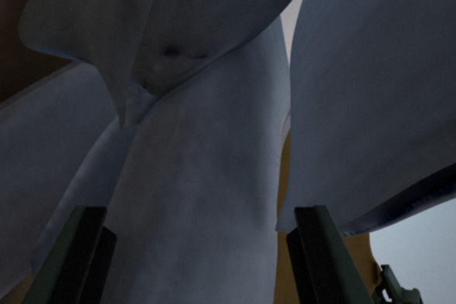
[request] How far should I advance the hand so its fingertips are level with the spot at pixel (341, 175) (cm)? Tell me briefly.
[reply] Something like 4.3 cm.
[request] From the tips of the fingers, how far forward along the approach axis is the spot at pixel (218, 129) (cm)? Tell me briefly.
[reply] Looks like 8.5 cm.
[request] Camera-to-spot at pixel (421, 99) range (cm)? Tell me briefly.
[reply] Roughly 13.8 cm.
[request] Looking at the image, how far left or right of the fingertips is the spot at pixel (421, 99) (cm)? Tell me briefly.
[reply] For the spot at pixel (421, 99): 10.1 cm to the right.
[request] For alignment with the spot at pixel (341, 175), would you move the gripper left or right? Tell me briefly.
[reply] I'd say right.
